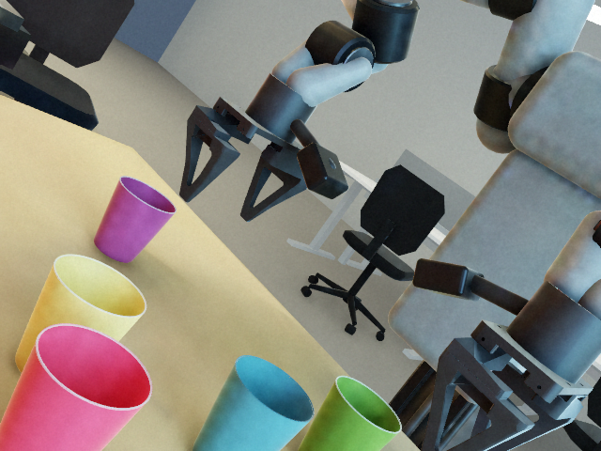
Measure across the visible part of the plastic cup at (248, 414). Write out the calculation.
Actual span ≈ 7.0 cm
Endpoints: (216, 398), (293, 437)
Span in pixels = √((293 − 216)² + (437 − 398)²) = 86 px
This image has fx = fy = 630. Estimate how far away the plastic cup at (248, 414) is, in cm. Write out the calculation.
Distance from the camera = focal length × actual span ÷ span in pixels = 630 × 7.0 ÷ 86 = 51.3 cm
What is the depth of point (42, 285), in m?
0.607
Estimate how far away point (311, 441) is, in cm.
60.3
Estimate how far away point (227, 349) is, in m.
0.735
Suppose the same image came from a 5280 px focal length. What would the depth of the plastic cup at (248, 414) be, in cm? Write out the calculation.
Distance from the camera = focal length × actual span ÷ span in pixels = 5280 × 7.0 ÷ 86 = 429.8 cm
